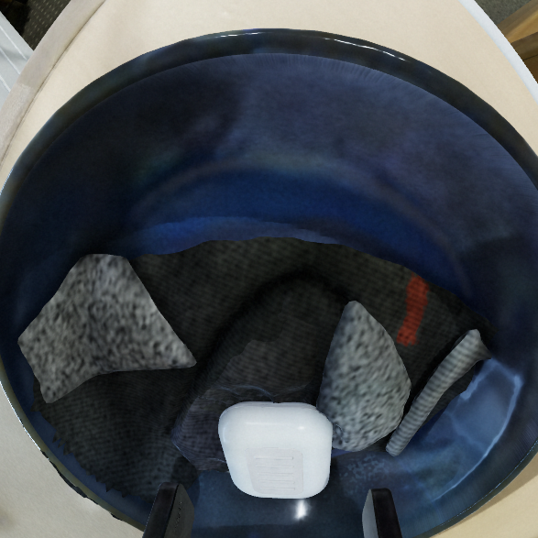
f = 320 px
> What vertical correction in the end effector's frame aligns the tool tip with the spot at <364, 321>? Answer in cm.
For the arm to point straight at the spot at <364, 321>, its up/down shift in the tool frame is 5.7 cm up.
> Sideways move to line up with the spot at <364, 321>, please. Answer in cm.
2.8 cm to the right to line up with the spot at <364, 321>.
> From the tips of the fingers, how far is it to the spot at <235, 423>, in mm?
Approximately 29 mm.
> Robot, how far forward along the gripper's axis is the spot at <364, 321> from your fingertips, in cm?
It's 2.3 cm.
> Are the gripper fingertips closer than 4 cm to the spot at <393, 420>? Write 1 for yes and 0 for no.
0
